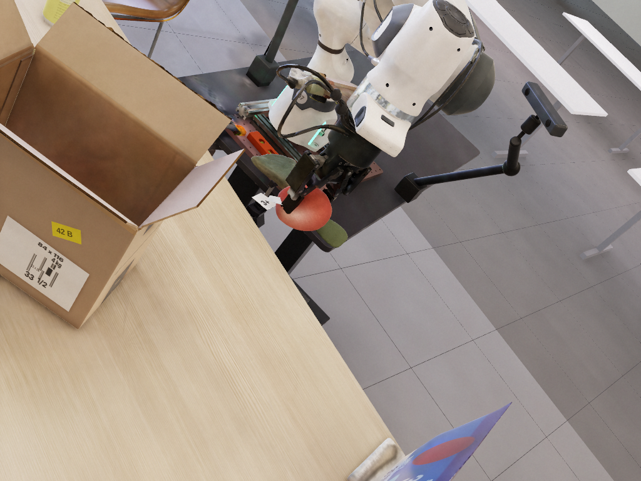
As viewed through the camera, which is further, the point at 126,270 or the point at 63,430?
the point at 126,270

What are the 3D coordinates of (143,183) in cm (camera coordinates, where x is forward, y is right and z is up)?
(120.2, -31.0, 9.9)

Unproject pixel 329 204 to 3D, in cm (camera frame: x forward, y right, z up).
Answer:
(101.2, 1.3, 5.3)

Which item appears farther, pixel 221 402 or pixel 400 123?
pixel 221 402

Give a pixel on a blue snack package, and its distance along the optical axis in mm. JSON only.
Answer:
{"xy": [449, 443], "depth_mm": 1156}

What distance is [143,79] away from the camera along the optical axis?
1.15 m

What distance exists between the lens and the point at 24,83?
3.834ft

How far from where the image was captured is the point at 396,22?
2.976 feet

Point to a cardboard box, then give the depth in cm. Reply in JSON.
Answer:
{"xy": [72, 227], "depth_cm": 101.7}

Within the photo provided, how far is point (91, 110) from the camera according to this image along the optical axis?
3.796 ft

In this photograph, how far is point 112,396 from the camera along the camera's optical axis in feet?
3.55

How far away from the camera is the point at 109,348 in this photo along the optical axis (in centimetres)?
114.0

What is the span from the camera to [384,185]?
2001 mm

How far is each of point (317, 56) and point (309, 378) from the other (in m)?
0.79

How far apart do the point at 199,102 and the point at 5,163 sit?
1.074 ft

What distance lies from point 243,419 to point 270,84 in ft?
3.75

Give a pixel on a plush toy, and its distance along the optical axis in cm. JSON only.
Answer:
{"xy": [308, 216], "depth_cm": 99.0}

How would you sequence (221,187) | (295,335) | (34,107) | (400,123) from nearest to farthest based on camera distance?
(400,123)
(34,107)
(295,335)
(221,187)

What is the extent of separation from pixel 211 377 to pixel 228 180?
69.4 cm

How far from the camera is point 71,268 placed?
1.06m
